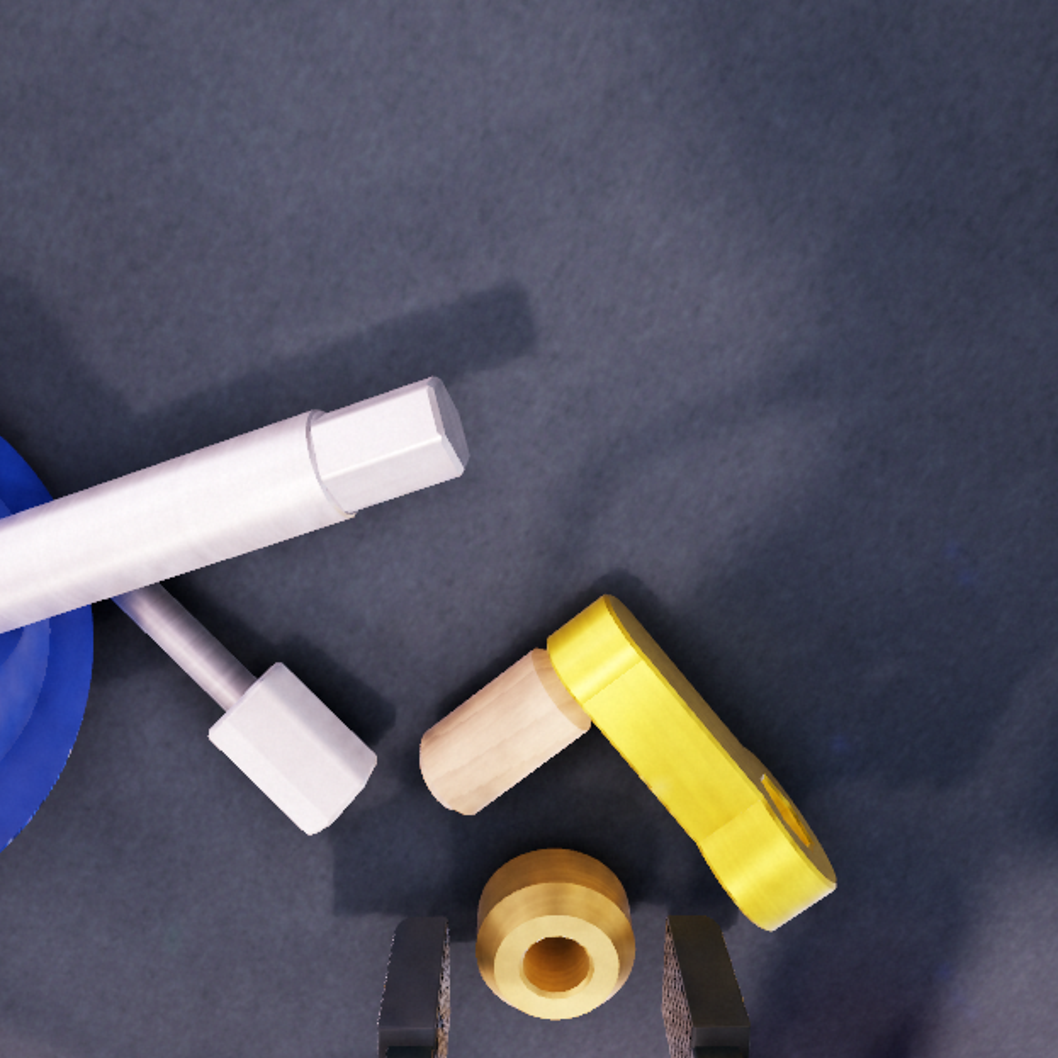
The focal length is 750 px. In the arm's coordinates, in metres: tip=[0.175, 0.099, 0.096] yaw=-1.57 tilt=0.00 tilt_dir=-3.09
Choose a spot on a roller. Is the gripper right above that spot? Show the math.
Roller: pixel (552, 943)
Spot straight below the gripper: (553, 906)
Offset right in the image: about 0.000 m
Offset up in the image: about -0.004 m
Image right, in the arm's axes = (cos(yaw), sin(yaw)) = (cos(-1.57), sin(-1.57)) = (0.001, -1.000)
Image up, in the arm's axes = (-sin(yaw), cos(yaw)) = (1.000, 0.001)
Move = offset right * image right + offset up * image up = 0.000 * (0.001, -1.000) + (-0.004) * (1.000, 0.001) = (-0.004, 0.000) m
Goal = tip + move = (0.175, 0.099) + (-0.004, 0.000) = (0.171, 0.099) m
Distance to move = sqrt((-0.004)^2 + 0.000^2) = 0.004 m
Lined up (within 0.02 m)? 0.004 < 0.02, so yes
